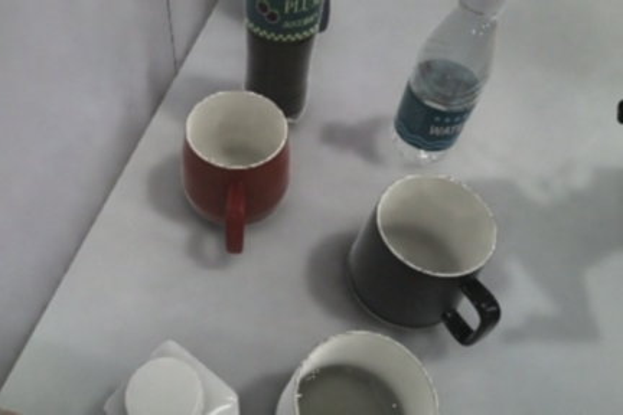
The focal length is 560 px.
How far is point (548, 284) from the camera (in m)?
0.456
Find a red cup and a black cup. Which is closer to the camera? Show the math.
Red cup: at (214, 177), depth: about 41.6 cm
Black cup: at (436, 237), depth: about 46.2 cm
Compare the depths: 41.6 < 46.2
Answer: red cup
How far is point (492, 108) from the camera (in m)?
0.560
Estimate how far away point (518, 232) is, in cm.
48.2
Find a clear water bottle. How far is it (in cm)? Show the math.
Pixel: (457, 43)
Edges: (414, 64), (482, 91)
Size in pixels = sqrt((482 - 414)^2 + (91 - 64)^2) = 73 px
True size: about 5.7 cm
Distance from the camera = focal length * true size / size in pixels = 560 * 5.7 / 73 = 43.7 cm
